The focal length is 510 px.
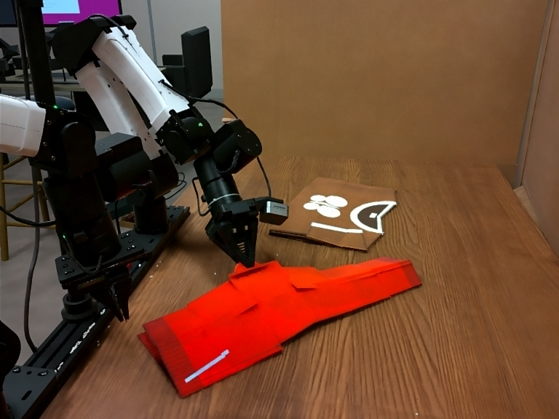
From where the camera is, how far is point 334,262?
0.96 metres

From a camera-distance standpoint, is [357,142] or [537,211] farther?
[357,142]

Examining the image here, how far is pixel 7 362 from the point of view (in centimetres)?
53.0

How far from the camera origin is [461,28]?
1.30 meters

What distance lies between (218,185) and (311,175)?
0.55 m

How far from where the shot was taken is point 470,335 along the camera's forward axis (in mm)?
760

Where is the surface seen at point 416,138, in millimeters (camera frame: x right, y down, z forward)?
(382, -198, 1432)

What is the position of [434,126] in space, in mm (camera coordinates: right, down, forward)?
(426, -229, 1410)

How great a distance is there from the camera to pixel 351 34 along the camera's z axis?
4.407 feet

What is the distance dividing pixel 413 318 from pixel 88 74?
26.89 inches

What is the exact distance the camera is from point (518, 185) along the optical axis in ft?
4.35

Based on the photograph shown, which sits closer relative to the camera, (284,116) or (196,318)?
(196,318)

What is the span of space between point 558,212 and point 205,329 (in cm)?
70.1

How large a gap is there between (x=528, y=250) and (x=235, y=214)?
579 mm

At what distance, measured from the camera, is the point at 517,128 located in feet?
4.53

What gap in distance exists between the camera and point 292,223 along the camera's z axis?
1.07 metres

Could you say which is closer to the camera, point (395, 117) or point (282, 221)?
point (282, 221)
